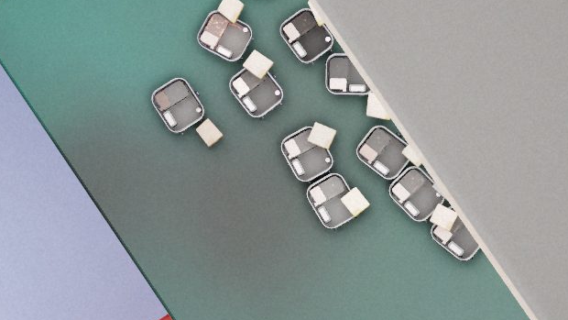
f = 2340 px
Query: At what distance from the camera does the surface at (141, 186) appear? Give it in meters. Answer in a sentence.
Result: The surface at (141, 186) sits 2.08 m from the camera.
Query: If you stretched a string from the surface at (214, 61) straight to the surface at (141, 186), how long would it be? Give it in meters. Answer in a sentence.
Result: The direct distance between the surface at (214, 61) and the surface at (141, 186) works out to 0.13 m.
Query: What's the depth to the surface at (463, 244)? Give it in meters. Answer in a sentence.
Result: In this image, the depth of the surface at (463, 244) is roughly 2.05 m.
